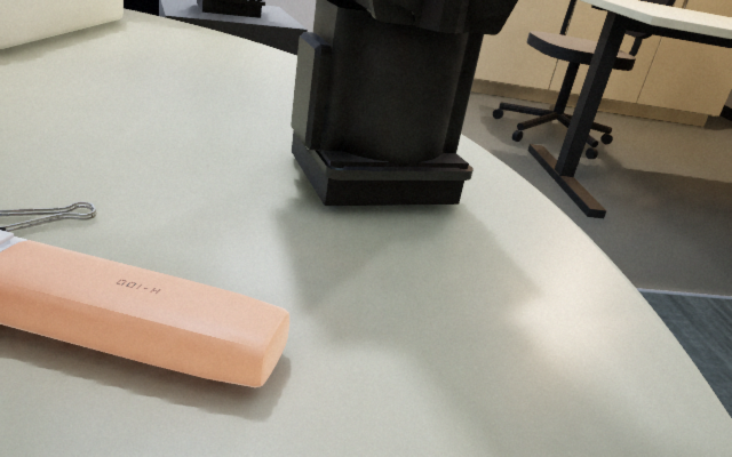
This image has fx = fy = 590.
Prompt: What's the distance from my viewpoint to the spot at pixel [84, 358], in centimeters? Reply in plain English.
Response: Somewhere near 14.4 cm.

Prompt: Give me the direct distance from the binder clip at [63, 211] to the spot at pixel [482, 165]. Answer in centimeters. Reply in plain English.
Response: Close to 20.1 cm.

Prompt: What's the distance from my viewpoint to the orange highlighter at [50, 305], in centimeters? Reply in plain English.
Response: Close to 13.9 cm.

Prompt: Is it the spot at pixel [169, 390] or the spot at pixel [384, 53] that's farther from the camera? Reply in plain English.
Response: It's the spot at pixel [384, 53].

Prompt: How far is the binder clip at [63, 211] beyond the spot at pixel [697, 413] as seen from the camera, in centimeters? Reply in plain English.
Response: I'd say 4.1 cm.

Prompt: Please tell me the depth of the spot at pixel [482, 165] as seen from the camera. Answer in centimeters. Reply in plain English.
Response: Its depth is about 31.4 cm.

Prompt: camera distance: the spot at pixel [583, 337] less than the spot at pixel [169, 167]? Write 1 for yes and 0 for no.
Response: 1

